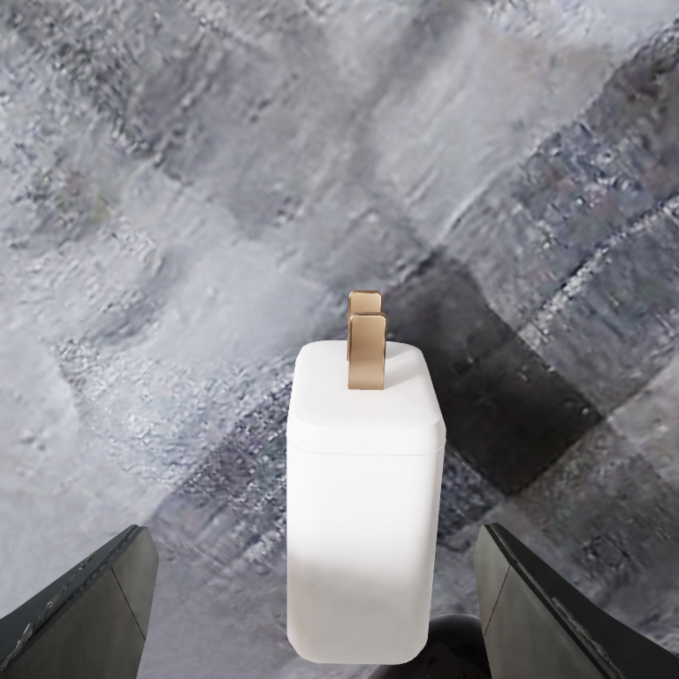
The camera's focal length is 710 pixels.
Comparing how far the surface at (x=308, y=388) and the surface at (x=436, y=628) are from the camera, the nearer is the surface at (x=308, y=388).
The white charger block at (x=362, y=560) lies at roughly 4.7 in from the camera.
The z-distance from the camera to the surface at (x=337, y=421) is 4.4 in.
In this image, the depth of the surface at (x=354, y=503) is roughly 4.5 in.
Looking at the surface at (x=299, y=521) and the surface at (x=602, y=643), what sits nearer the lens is the surface at (x=602, y=643).
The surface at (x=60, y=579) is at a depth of 3.7 in.
